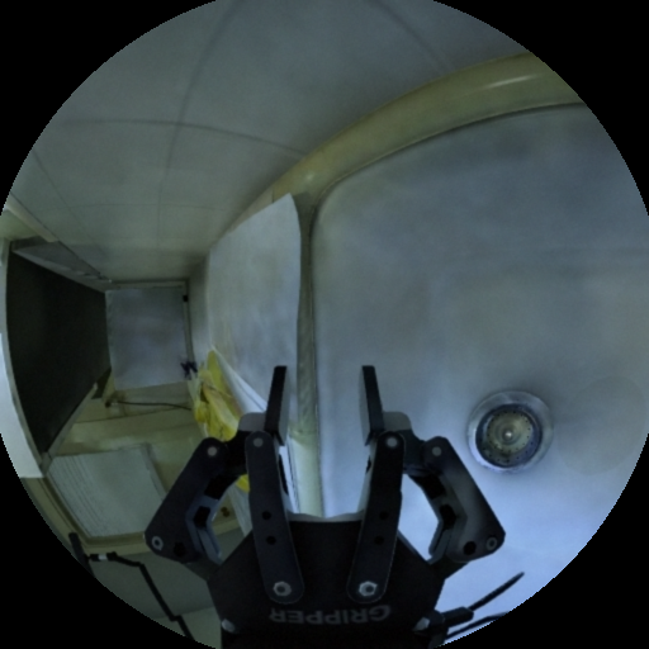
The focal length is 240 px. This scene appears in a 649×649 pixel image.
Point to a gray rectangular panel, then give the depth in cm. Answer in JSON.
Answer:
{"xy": [146, 312], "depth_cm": 54.3}

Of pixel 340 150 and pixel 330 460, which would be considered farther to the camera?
pixel 330 460

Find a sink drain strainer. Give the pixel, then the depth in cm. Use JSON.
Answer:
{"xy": [508, 434], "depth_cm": 19.6}

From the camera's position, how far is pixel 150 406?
891 millimetres

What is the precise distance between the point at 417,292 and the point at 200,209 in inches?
9.75

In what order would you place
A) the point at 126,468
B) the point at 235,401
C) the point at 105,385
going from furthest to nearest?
the point at 126,468 → the point at 105,385 → the point at 235,401

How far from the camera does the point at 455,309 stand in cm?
24.0

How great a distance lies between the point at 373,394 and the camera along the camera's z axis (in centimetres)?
10.2

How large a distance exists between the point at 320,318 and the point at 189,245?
0.283 meters

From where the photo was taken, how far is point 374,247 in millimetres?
191

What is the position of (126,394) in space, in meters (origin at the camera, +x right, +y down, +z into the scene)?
(-0.950, 0.337, 0.812)

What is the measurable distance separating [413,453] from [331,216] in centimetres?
15.8

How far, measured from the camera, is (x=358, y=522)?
0.060 meters

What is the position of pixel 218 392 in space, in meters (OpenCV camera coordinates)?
(-0.149, 0.096, 0.301)

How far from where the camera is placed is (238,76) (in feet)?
0.195

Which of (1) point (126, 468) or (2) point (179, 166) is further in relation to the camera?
(1) point (126, 468)

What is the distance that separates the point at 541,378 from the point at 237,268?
350 mm

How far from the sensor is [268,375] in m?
0.203

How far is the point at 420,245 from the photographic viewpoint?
0.194 meters
